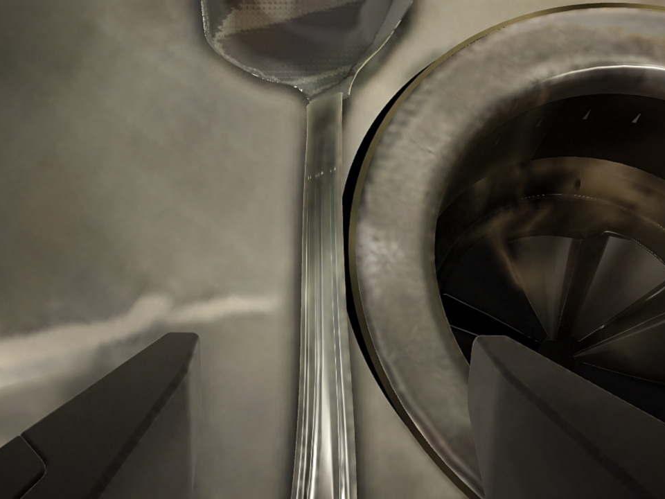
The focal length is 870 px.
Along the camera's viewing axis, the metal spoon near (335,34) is 0.177 m out.
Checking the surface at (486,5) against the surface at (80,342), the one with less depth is the surface at (80,342).
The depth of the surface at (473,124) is 0.175 m.
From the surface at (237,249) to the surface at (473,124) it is 0.054 m.
